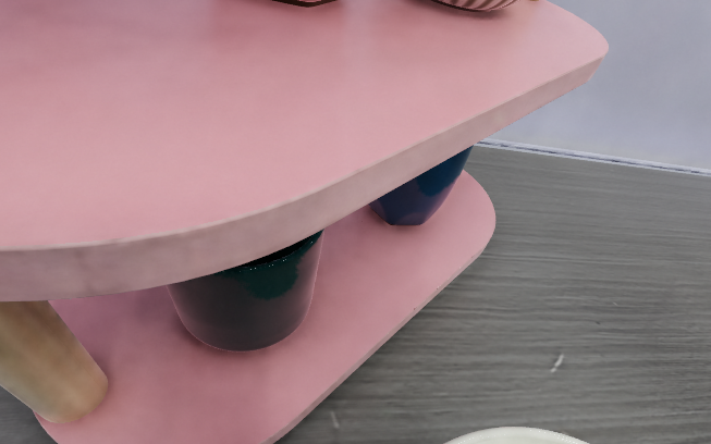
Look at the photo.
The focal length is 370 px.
<question>is the spot at [466, 307] nearer to camera compared to the spot at [615, 174]
Answer yes or no.</question>
<answer>yes</answer>
<question>Figure out whether the spot at [280, 264] or the spot at [306, 367] is nearer the camera. Reply in plain English.</question>
<answer>The spot at [306, 367] and the spot at [280, 264] differ in depth, and the closer of them is the spot at [280, 264].</answer>
<question>which is nearer, the spot at [189, 250] or the spot at [565, 186]
Reply in plain English.</question>
<answer>For the spot at [189, 250] versus the spot at [565, 186], closer to the camera is the spot at [189, 250].</answer>
<question>What is the true 3D distance from the spot at [565, 186] to the spot at [466, 307]? Reply in plain English.</question>
<answer>The distance of the spot at [565, 186] from the spot at [466, 307] is about 28.2 centimeters.</answer>
<question>Estimate depth: the spot at [68, 7]. Reply in plain English.</question>
<answer>The estimated depth of the spot at [68, 7] from the camera is 13.7 centimeters.</answer>
<question>what is distance between the spot at [280, 264] and the spot at [306, 367]
Reply in plain English.</question>
<answer>The estimated distance from the spot at [306, 367] to the spot at [280, 264] is 8.7 centimeters.</answer>
